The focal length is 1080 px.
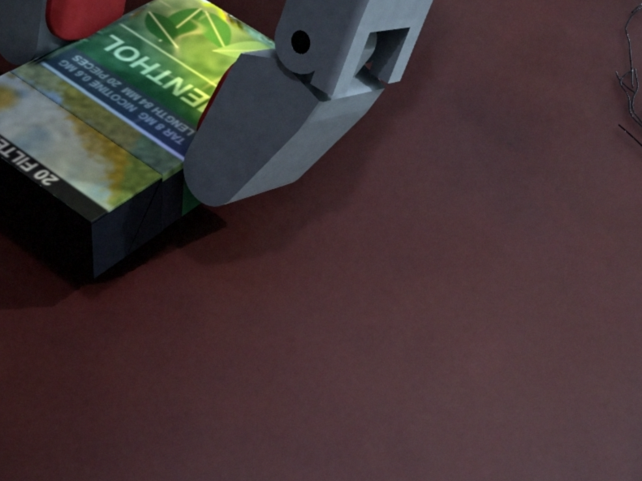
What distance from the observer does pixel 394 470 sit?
0.940 feet

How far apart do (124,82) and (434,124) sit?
0.115 meters

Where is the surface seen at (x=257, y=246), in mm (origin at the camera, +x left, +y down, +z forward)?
(20, 2, 336)

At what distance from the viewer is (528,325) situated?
32.6 cm

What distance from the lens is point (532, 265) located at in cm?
34.3

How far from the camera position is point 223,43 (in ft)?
1.131

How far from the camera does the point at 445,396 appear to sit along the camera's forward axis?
0.305 m

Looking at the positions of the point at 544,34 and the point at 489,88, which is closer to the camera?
the point at 489,88

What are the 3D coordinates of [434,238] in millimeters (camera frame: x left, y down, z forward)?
(-37, -1, 346)

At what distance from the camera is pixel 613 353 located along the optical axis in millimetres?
322

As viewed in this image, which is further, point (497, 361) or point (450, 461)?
point (497, 361)

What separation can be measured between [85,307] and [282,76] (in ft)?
0.294

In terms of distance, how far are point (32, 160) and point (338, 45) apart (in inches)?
3.65

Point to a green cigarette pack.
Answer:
[83, 165]

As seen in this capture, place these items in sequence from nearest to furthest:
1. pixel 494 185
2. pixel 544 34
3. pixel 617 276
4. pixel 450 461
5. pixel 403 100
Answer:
pixel 450 461
pixel 617 276
pixel 494 185
pixel 403 100
pixel 544 34

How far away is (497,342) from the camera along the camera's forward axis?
320mm

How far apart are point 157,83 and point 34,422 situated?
10.7 cm

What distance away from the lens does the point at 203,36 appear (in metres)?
0.346
